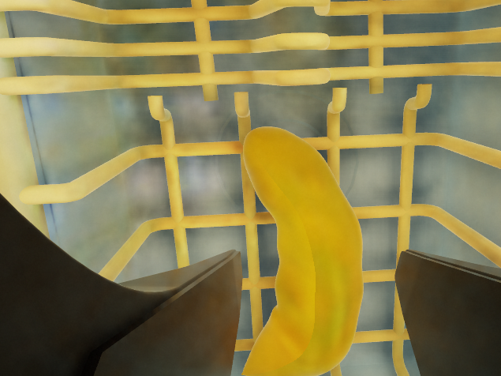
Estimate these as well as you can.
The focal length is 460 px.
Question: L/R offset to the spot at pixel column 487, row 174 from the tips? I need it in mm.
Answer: Right 50 millimetres.

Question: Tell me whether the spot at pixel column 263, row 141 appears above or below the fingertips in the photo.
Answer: Above.

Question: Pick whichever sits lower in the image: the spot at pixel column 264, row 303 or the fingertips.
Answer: The spot at pixel column 264, row 303.

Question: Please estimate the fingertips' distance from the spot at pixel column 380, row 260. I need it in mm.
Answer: About 50 millimetres.

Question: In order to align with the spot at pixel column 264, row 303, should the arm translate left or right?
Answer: Left.

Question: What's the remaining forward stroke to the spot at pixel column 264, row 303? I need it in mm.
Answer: About 20 millimetres.

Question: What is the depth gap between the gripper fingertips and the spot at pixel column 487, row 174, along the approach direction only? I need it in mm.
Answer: About 22 millimetres.

